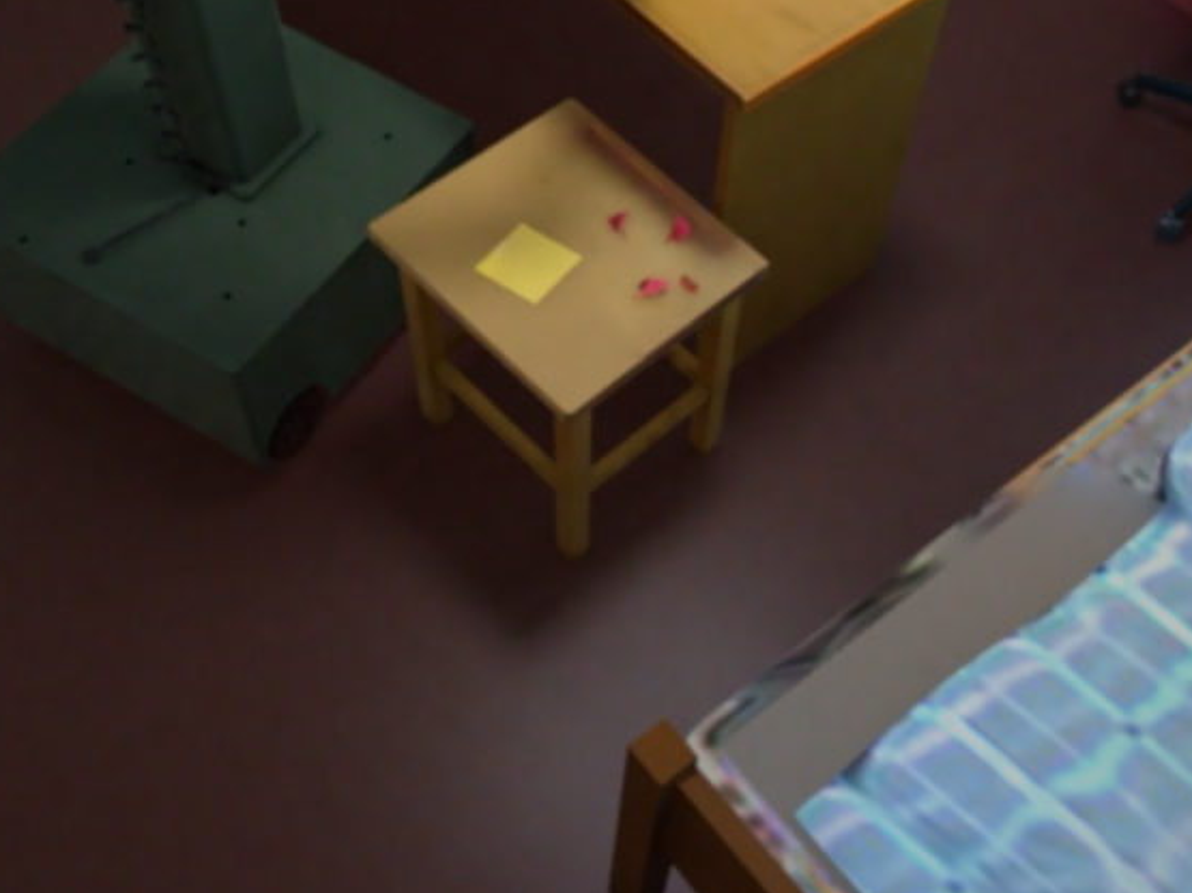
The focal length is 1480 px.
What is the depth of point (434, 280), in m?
1.957
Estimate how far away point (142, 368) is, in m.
2.204
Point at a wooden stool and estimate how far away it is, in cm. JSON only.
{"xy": [561, 359], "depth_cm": 191.1}
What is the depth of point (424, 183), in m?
2.273
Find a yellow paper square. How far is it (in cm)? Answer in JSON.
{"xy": [507, 265], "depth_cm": 198.1}
